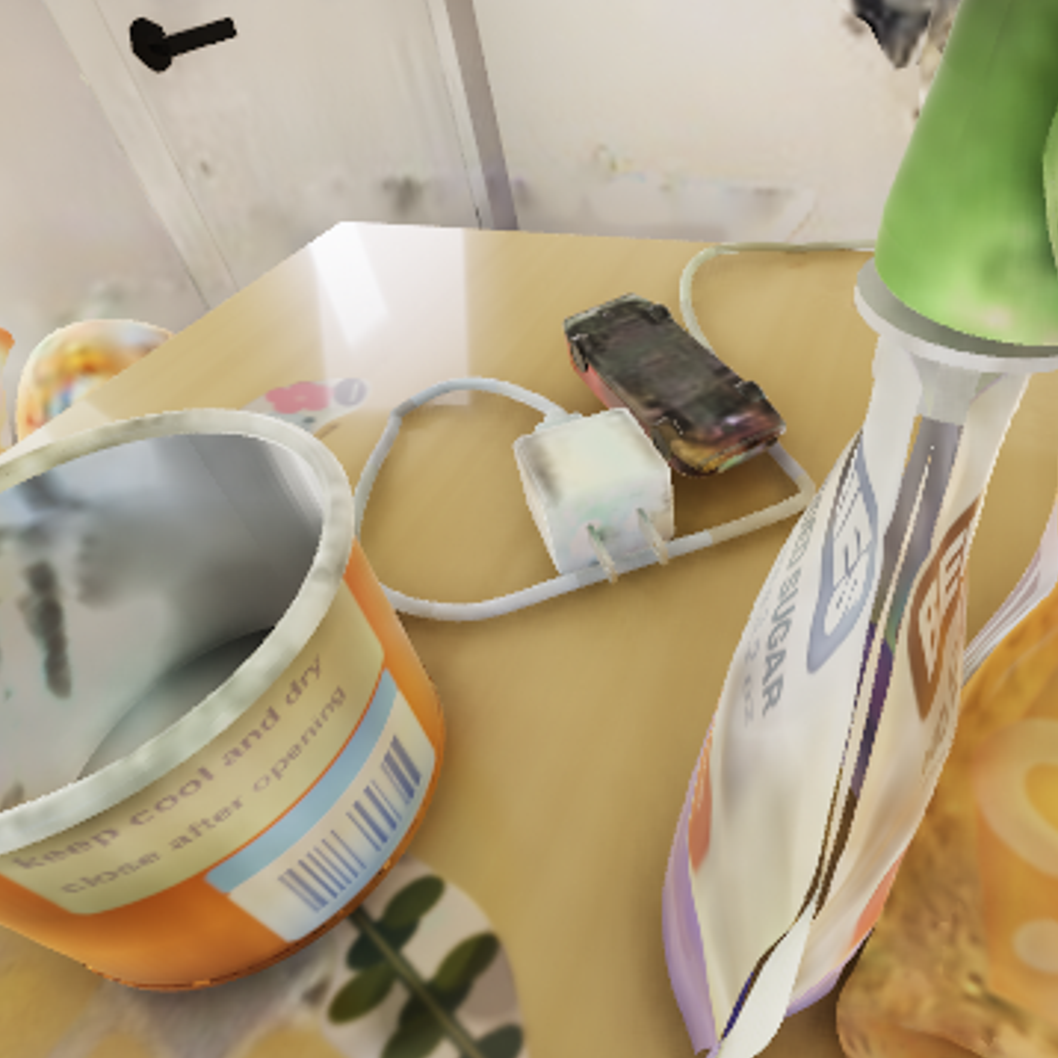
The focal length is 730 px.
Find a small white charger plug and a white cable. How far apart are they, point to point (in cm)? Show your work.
Small white charger plug: pixel (604, 495), depth ≈ 16.6 cm
White cable: pixel (388, 432), depth ≈ 22.8 cm
Difference in the image plane ≈ 7.2 cm
Depth difference = 22.8 − 16.6 = 6.2 cm
Total distance = √(difference in the image plane² + depth difference²) = √(7.2² + 6.2²) = 9.5 cm
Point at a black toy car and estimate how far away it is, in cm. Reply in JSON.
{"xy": [681, 379], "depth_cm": 20.2}
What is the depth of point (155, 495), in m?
0.14
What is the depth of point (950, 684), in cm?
6.1
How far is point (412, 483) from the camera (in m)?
0.21
